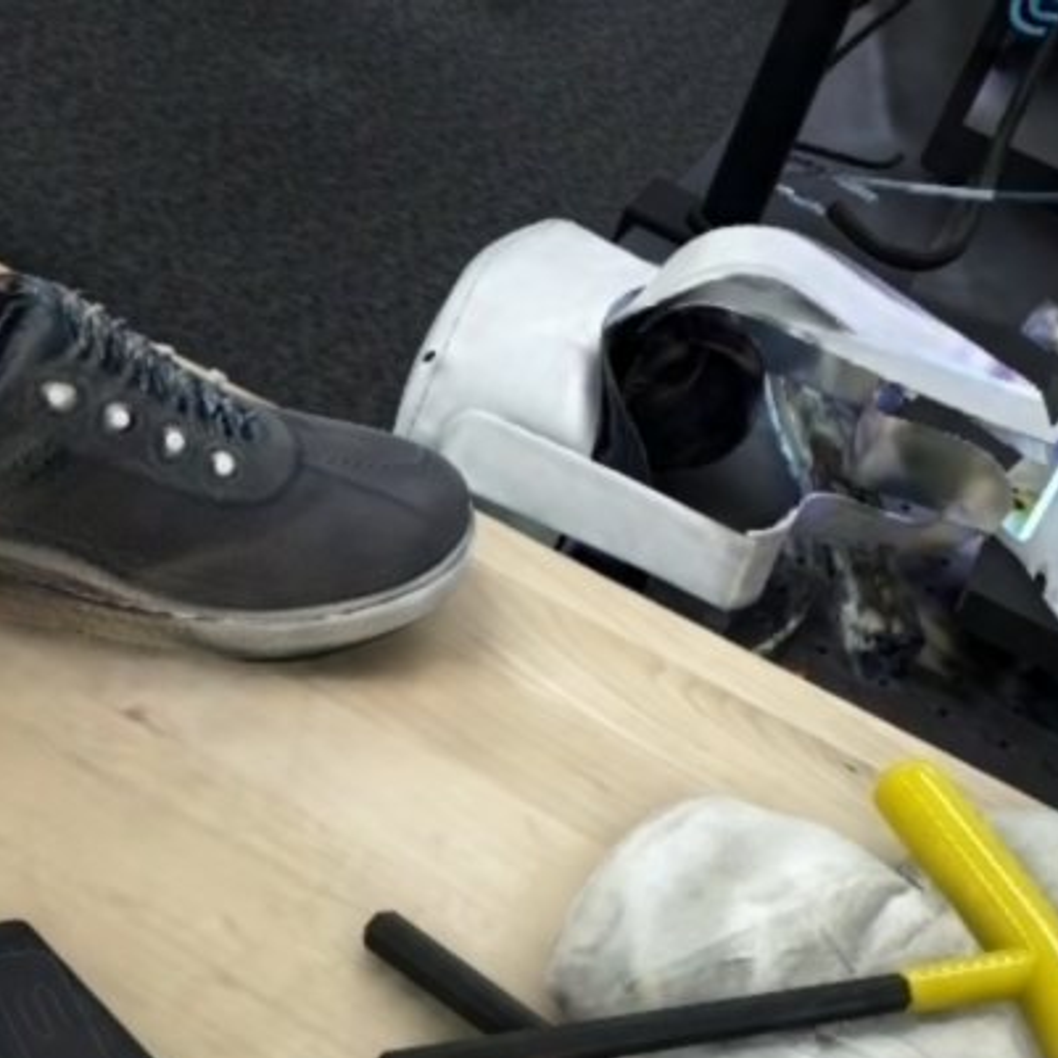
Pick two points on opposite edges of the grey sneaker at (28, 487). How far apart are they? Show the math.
True size ≈ 8.5 cm
Opposite edges: (6, 617), (63, 288)
Size in the image = √((63 - 6)² + (617 - 288)²) = 334 px
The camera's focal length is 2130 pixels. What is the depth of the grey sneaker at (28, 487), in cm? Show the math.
Distance from the camera = focal length · true size / size in the image = 2130 · 8.5 / 334 = 54.2 cm
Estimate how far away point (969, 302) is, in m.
1.087
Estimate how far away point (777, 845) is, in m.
0.529
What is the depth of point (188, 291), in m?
2.290
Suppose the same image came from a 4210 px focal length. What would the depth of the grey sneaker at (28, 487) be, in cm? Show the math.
Distance from the camera = focal length · true size / size in the image = 4210 · 8.5 / 334 = 107.1 cm
